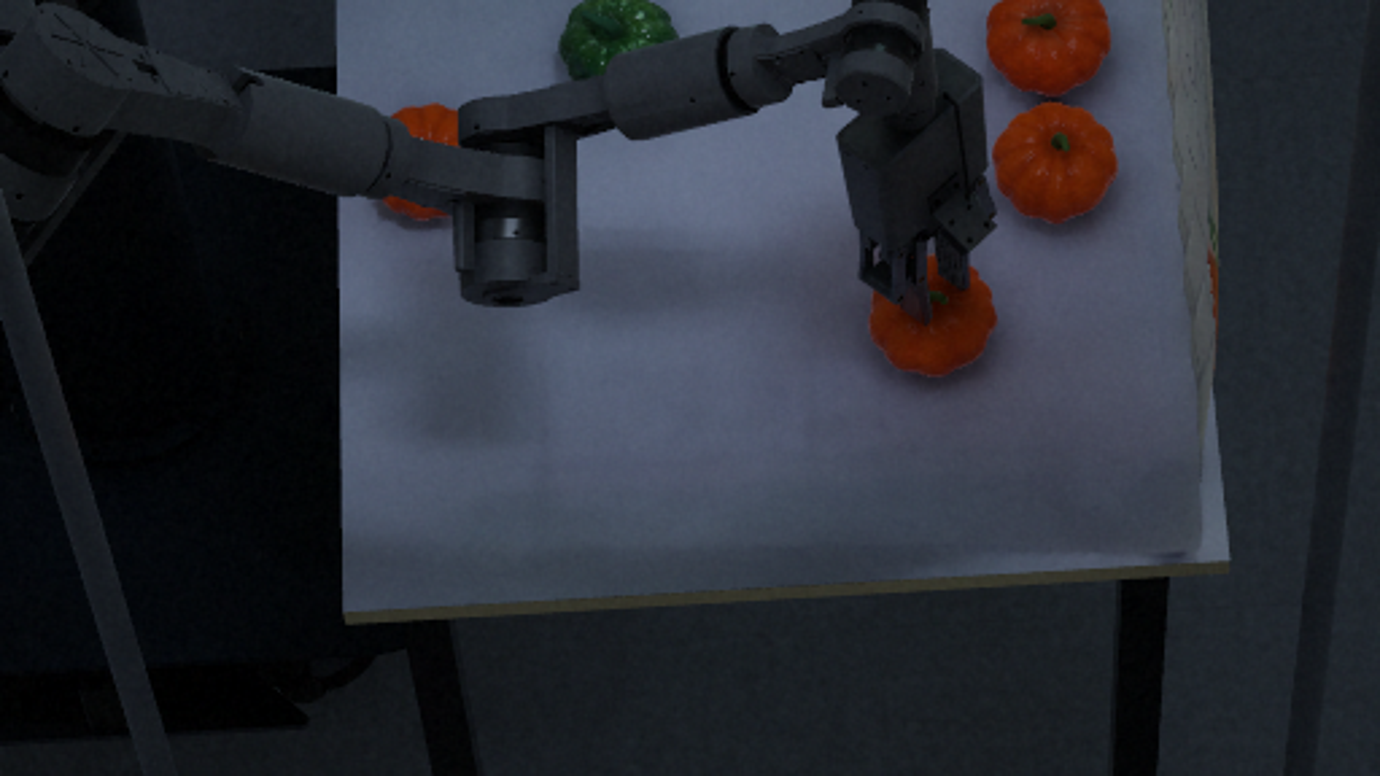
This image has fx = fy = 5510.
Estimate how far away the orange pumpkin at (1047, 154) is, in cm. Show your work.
Real size ≈ 8.4 cm
Opposite edges: (1011, 118), (1096, 204)
Apparent size = √((1096 - 1011)² + (204 - 118)²) = 121 px
Distance from the camera = focal length × real size / apparent size = 5510 × 8.4 / 121 = 382.5 cm
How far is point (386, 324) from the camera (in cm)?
374.3
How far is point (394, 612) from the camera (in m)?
3.641
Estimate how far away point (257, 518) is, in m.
4.224
